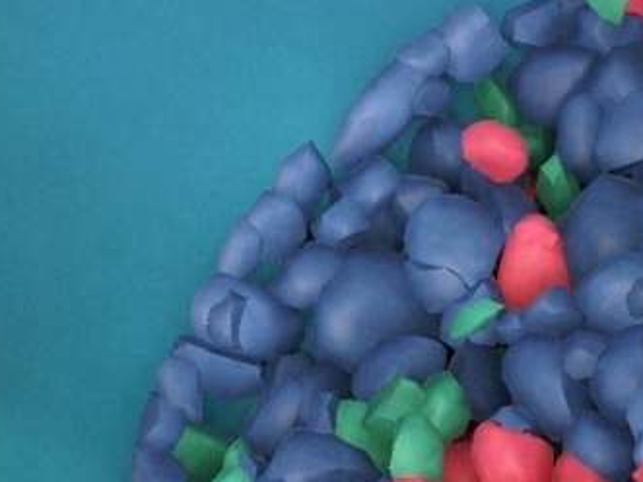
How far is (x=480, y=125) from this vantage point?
0.175 meters

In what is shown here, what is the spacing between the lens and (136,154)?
168 millimetres

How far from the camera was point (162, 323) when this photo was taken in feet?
0.561

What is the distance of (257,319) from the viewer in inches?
6.84

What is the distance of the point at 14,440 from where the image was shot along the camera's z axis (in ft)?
0.519

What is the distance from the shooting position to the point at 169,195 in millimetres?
171

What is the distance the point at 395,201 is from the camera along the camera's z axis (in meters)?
0.178

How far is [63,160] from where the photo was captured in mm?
163
